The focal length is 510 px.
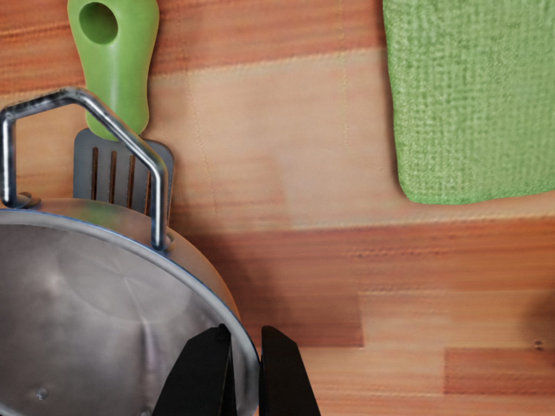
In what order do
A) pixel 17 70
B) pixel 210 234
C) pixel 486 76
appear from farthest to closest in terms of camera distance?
1. pixel 210 234
2. pixel 17 70
3. pixel 486 76

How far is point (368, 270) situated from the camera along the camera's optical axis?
0.588 ft

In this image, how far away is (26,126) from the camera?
166 mm

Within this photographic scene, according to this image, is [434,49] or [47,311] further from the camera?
[47,311]

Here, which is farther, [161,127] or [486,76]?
[161,127]

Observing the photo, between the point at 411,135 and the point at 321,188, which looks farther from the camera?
the point at 321,188

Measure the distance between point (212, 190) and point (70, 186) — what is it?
0.052 meters

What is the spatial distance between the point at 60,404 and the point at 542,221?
0.164 m

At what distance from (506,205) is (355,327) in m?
0.074

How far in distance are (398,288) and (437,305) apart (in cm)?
1.6

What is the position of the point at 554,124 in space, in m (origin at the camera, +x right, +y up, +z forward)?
(0.074, 0.022, 0.134)

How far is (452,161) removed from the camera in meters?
0.144

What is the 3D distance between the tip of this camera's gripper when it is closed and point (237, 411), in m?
0.018

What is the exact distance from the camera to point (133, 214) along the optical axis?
0.122 meters

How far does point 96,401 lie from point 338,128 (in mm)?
118

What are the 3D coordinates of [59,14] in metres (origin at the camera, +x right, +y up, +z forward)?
(-0.062, 0.055, 0.143)

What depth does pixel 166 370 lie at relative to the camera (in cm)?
16.8

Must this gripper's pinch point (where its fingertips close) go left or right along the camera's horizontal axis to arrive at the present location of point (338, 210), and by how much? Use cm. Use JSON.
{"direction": "right", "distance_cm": 2.8}

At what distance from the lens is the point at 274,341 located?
0.396 ft

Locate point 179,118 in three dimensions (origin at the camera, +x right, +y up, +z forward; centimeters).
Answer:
(-3.0, 2.8, 15.6)

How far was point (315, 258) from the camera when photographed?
7.08 inches

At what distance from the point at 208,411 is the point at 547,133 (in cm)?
11.1

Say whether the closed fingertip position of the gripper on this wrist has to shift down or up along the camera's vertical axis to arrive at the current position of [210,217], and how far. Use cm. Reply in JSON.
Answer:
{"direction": "up", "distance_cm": 3.6}

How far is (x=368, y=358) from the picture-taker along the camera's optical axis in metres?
0.206

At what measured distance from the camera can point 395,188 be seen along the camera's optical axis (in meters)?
0.159

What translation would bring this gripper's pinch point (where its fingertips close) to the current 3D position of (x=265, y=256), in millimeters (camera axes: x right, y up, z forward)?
(3, 21, 50)

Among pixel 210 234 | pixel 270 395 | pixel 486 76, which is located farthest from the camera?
pixel 210 234
